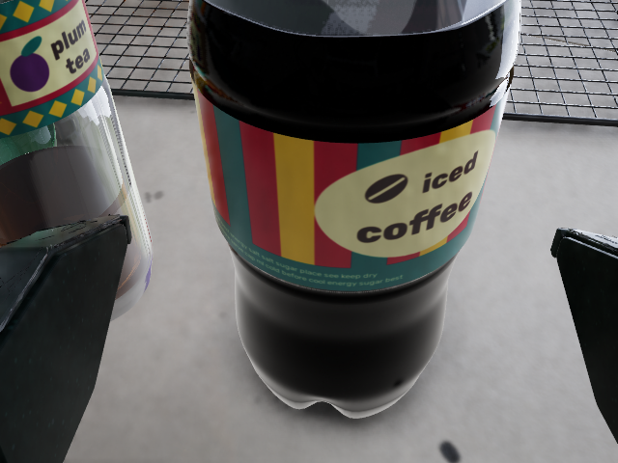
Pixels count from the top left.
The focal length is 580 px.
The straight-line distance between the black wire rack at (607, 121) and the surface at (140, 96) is 232 millimeters.
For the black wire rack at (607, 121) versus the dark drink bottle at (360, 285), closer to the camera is the dark drink bottle.
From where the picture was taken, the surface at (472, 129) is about 102 millimeters away.
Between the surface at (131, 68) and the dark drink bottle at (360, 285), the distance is 252 millimeters.
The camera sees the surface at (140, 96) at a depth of 304 millimeters.
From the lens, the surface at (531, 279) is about 215 millimeters away.
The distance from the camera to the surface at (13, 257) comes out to 78 millimeters.
